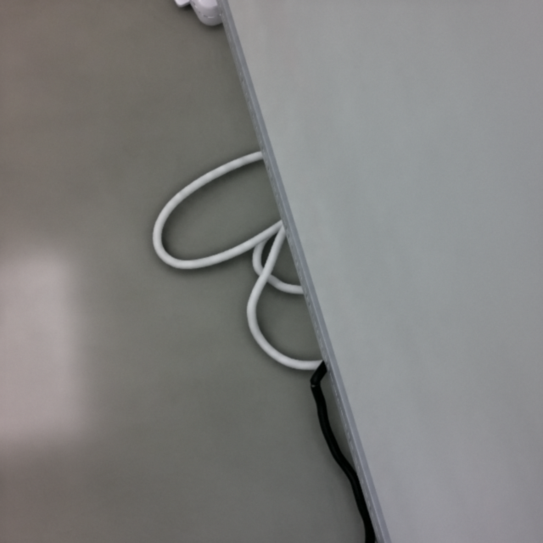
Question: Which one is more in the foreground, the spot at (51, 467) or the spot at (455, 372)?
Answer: spot at (455, 372)

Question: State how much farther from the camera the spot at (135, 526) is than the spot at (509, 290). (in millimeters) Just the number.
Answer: 385

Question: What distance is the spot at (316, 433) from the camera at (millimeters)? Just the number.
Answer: 688

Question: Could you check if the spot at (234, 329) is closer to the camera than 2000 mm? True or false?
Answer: True

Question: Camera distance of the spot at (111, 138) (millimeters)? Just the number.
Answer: 750

